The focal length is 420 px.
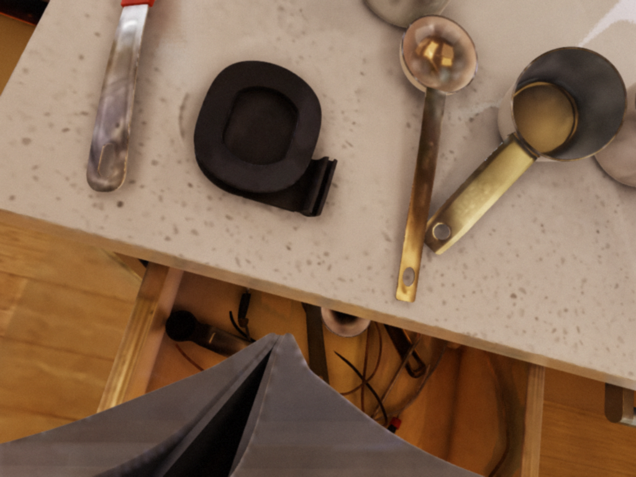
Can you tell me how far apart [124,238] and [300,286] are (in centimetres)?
7.8

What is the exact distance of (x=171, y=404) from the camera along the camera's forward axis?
45 mm

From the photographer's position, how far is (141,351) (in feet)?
0.750

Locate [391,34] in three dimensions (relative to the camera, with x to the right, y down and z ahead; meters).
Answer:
(0.041, -0.114, 0.235)

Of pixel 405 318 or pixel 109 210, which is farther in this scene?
pixel 405 318

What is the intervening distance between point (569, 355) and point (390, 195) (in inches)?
4.89

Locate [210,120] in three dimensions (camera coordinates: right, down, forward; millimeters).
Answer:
(-47, -51, 182)

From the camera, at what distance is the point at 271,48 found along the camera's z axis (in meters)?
0.214

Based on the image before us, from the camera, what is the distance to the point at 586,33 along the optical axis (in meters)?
0.276

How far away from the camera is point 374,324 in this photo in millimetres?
355

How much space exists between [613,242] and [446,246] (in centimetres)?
11.0

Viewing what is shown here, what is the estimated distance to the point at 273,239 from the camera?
0.630 ft

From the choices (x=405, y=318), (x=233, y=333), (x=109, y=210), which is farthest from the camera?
(x=233, y=333)

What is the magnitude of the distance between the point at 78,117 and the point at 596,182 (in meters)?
0.277

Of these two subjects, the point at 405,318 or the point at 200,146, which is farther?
the point at 405,318

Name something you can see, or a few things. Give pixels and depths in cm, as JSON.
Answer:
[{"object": "steel measuring cup", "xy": [568, 109], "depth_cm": 23.4}, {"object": "metal measuring spoon", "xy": [435, 59], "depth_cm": 23.4}, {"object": "long black utensil", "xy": [183, 328], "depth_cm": 31.5}]

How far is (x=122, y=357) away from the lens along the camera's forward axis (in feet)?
0.738

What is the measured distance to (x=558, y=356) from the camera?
215mm
